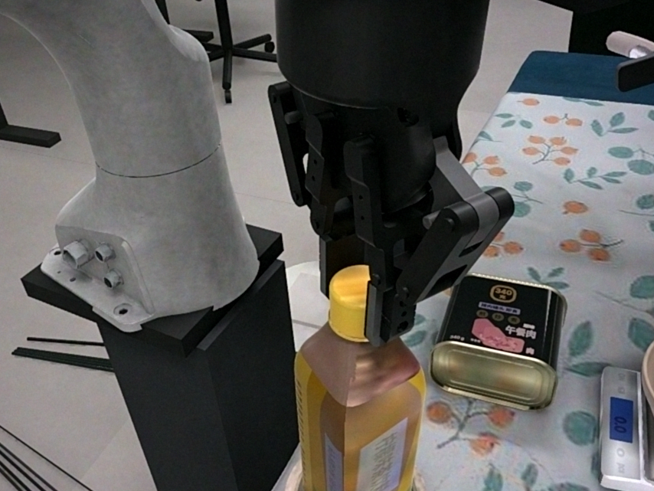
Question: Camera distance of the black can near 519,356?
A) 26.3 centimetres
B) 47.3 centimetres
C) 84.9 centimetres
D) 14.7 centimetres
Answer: B

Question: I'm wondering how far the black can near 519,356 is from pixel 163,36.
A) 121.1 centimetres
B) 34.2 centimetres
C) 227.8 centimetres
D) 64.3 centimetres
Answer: B

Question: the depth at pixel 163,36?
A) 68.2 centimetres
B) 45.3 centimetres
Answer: B

